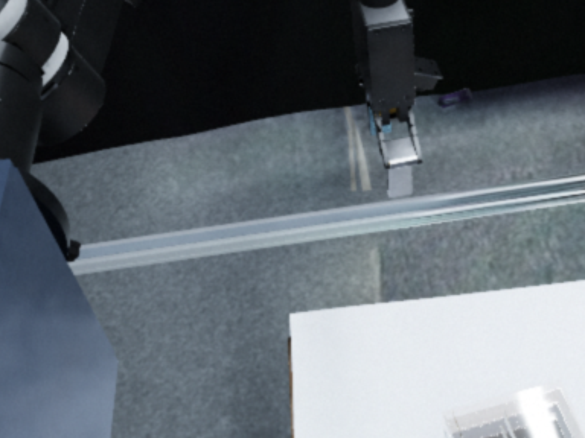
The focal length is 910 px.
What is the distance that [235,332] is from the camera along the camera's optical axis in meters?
1.933

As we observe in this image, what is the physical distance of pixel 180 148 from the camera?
2306mm

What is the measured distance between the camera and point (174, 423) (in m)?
1.823

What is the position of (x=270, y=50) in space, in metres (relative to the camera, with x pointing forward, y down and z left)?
(2.158, -0.403, 0.052)

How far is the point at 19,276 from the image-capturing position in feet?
1.773

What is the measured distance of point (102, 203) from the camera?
7.301 feet

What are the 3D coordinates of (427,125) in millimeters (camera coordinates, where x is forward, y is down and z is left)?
(2228, -232, -335)

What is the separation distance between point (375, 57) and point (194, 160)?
1.525 meters

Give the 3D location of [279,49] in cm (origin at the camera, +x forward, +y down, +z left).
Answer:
(215.5, -40.6, 3.0)

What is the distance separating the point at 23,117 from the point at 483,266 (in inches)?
54.96

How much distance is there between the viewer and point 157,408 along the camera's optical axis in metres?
1.849

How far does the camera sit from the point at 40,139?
81.8cm

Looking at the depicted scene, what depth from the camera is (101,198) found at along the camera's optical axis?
7.336ft

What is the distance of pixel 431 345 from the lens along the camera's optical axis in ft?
3.700
